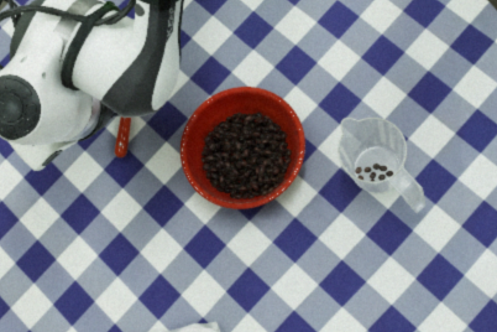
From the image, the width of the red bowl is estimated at 0.16 meters.
